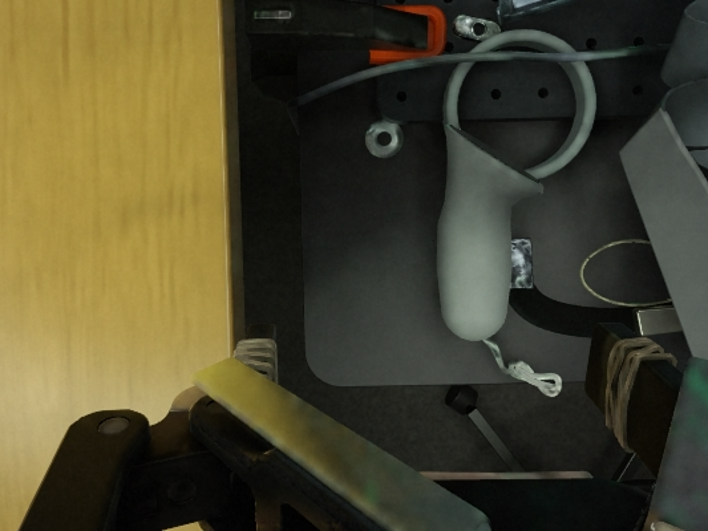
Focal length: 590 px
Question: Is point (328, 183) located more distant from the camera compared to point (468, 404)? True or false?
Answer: false

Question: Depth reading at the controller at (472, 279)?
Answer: about 29.7cm

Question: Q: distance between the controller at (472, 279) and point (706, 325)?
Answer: about 10.8cm

